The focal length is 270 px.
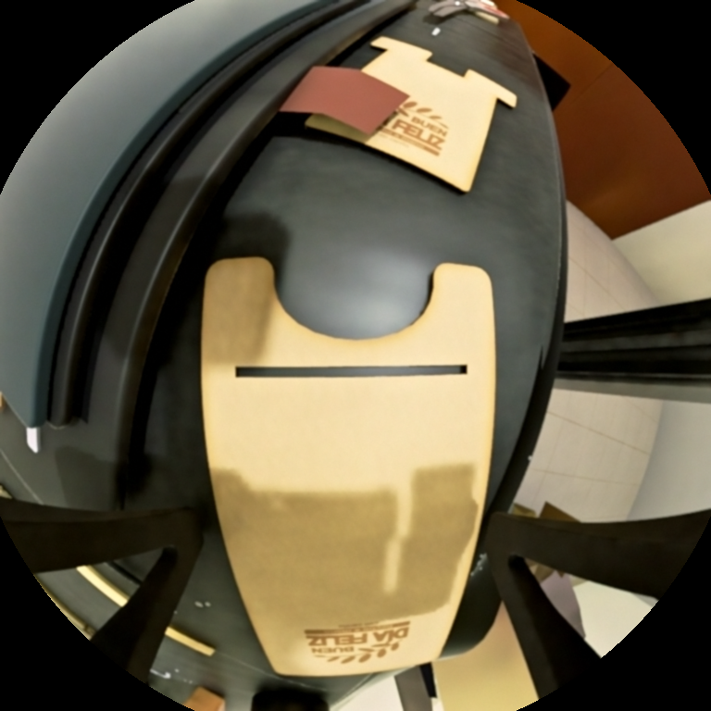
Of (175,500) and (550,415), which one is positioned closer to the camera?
(175,500)

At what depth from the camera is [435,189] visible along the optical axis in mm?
77

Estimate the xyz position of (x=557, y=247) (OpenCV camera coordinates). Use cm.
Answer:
(8.4, -4.5, 8.3)

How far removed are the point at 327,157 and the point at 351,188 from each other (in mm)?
16

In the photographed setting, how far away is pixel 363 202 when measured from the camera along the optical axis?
0.244 feet

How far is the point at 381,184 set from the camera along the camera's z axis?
2.97 inches

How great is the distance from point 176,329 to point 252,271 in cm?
2.9

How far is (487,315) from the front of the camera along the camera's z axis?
0.07 meters

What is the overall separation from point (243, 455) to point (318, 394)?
2.7 cm

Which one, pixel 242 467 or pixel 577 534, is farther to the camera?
pixel 242 467

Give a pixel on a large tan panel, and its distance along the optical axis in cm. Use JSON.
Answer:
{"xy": [304, 540], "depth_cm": 6.6}

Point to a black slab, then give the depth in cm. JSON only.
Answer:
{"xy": [81, 469], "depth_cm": 4.4}

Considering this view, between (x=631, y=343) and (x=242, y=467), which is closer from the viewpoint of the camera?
(x=242, y=467)

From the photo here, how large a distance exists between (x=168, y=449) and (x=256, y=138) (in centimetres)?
11.0

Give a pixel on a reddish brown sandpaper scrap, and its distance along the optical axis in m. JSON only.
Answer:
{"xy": [367, 93], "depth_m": 0.061}

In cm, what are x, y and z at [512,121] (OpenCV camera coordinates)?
(8.2, -12.2, 8.5)

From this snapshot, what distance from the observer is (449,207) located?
0.08 meters

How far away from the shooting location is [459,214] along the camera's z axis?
78 millimetres

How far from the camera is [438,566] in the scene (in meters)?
0.07

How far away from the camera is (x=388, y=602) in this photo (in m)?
0.07
